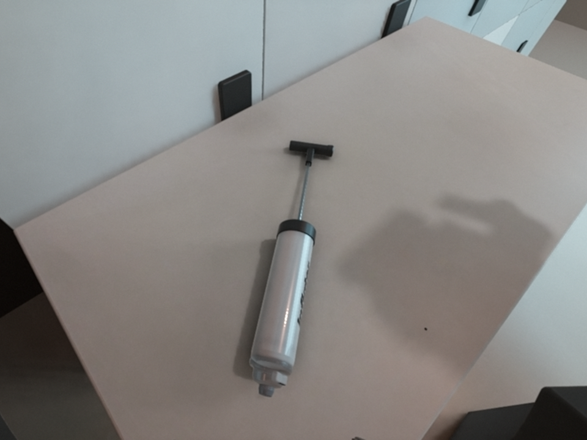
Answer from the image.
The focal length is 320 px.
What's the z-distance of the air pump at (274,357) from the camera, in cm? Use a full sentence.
The air pump at (274,357) appears at a camera distance of 23.7 cm.
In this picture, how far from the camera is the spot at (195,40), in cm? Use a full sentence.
The spot at (195,40) is at a depth of 35.5 cm.
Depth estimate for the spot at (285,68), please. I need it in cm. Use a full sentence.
From where the picture was taken, the spot at (285,68) is about 49.6 cm away.
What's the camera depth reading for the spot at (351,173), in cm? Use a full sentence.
The spot at (351,173) sits 40.1 cm from the camera.
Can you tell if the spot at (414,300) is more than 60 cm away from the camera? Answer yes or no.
no
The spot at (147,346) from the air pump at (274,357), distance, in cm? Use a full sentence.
A string stretched from the spot at (147,346) to the air pump at (274,357) would measure 11.3 cm.
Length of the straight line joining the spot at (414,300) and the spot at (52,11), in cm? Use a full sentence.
In the real scene, the spot at (414,300) and the spot at (52,11) are separated by 40.3 cm, point to point.
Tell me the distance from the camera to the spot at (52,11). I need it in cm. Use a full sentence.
From the lens, the spot at (52,11) is about 24.4 cm away.
